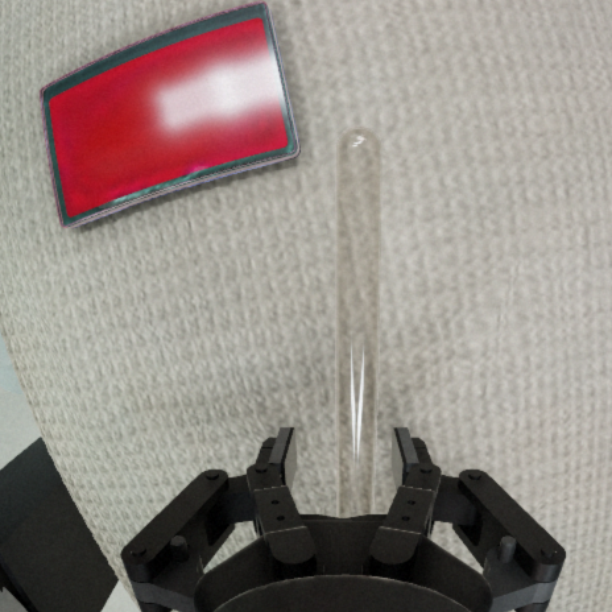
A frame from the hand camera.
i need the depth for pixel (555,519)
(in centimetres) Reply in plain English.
Roughly 21.8 cm.

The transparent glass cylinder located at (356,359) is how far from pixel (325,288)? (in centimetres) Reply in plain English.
It comes to 3.8 cm.

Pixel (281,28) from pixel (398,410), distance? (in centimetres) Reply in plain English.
Approximately 19.6 cm.

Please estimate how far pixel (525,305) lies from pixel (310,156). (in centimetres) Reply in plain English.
My estimate is 12.3 cm.

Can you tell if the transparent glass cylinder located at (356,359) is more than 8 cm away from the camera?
Yes.

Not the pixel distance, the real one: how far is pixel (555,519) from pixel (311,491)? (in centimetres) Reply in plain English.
They're about 15.0 cm apart.

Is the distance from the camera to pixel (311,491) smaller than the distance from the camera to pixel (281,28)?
No.

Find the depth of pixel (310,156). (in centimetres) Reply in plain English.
Roughly 19.8 cm.

